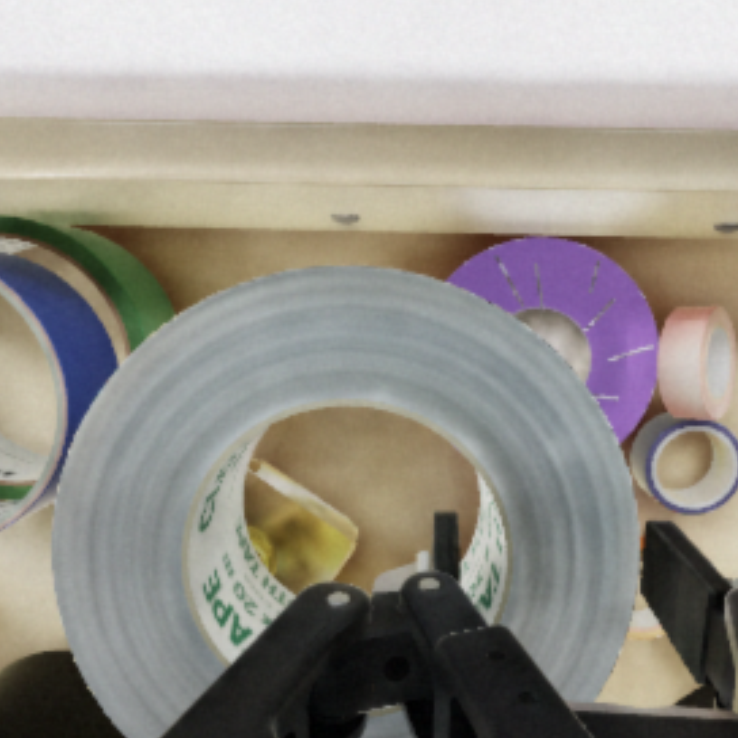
The actual distance between the large grey duct tape at (188, 427) and the spot at pixel (400, 28) is close to 3.6 inches.
The large grey duct tape at (188, 427) is at a depth of 5.4 inches.
Looking through the camera, the spot at pixel (419, 416) is about 5.2 inches away.
